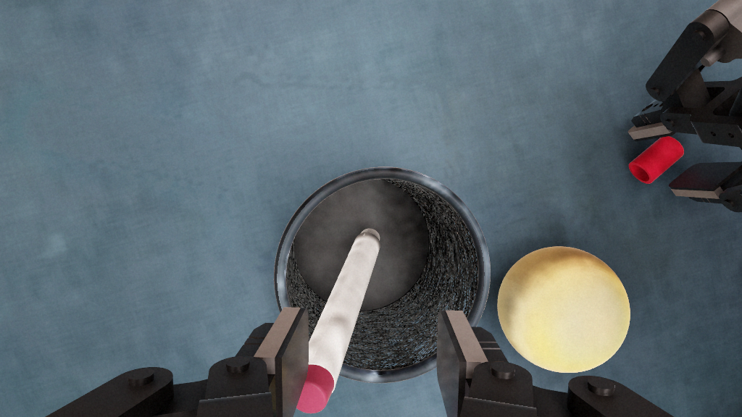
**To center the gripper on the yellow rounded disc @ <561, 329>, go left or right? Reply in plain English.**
To line up with the yellow rounded disc @ <561, 329>, the gripper must shift right.

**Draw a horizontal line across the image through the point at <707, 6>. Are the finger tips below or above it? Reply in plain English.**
The finger tips appear below the point at <707, 6> in the image.

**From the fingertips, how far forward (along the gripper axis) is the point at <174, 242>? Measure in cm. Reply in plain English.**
For the fingertips to be even with the point at <174, 242>, the arm must advance 12.8 cm.

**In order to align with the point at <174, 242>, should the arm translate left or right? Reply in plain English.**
For alignment with the point at <174, 242>, the direction of travel is left.

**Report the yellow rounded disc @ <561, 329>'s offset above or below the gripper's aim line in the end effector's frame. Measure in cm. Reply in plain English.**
The up/down move of the end effector in its own frame that lines it up with the yellow rounded disc @ <561, 329> is 2.9 cm down.

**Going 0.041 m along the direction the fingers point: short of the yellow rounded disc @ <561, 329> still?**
yep

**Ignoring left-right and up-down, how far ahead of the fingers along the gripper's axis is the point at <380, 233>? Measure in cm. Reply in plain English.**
Ignoring sideways offset, the point at <380, 233> is ahead of the fingertips along the approach axis by 14.0 cm.

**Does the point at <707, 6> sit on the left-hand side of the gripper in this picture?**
nope

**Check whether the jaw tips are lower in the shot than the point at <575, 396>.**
Nope.

